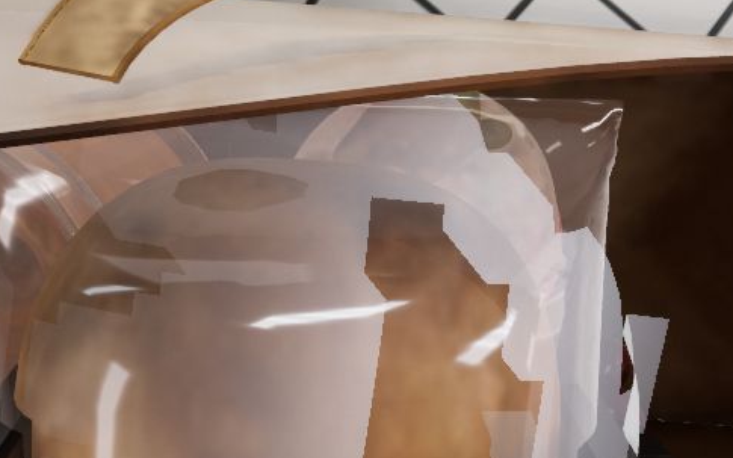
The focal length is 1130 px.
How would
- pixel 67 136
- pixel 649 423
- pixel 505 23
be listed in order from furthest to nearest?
pixel 649 423
pixel 505 23
pixel 67 136

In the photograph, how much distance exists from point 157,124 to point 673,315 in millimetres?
293

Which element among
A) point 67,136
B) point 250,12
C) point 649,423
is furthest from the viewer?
point 649,423

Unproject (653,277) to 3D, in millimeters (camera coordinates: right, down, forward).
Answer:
(87, 15, 341)

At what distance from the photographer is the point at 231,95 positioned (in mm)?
81

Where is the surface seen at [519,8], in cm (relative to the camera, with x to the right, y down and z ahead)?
(4.5, -6.5, 33.0)

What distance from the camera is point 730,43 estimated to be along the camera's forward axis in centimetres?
31.9

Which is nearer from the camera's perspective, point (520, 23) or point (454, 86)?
point (454, 86)

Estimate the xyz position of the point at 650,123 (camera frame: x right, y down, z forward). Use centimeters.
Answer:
(8.4, -3.1, 33.4)

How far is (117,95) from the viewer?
94 millimetres

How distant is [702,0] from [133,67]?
0.790ft

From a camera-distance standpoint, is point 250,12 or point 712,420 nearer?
point 250,12

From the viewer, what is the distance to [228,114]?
0.236 feet

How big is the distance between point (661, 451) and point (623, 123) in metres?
0.206

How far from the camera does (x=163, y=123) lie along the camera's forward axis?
2.83 inches

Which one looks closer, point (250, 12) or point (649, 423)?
point (250, 12)

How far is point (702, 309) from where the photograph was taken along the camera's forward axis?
0.343 metres

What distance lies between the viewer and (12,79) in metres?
0.125

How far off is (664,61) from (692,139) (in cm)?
27.4

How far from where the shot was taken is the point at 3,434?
0.413 feet

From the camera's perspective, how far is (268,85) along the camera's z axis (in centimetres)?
8.8

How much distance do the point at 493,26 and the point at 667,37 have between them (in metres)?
0.052

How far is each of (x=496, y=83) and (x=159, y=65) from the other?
70mm
